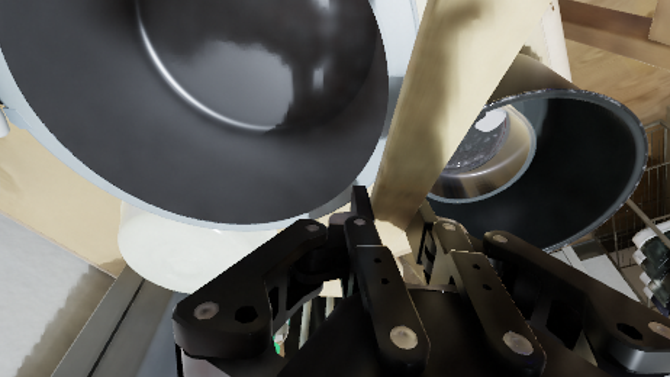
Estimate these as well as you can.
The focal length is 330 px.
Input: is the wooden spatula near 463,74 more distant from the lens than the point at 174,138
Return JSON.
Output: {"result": false}
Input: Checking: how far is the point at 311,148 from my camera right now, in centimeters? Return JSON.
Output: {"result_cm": 33.5}
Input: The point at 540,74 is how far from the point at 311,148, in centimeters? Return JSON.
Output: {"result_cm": 23.1}
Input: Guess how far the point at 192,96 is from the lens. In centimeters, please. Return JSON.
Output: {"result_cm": 34.9}
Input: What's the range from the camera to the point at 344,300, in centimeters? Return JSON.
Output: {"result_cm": 9.8}
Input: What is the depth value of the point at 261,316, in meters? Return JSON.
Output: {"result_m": 0.081}
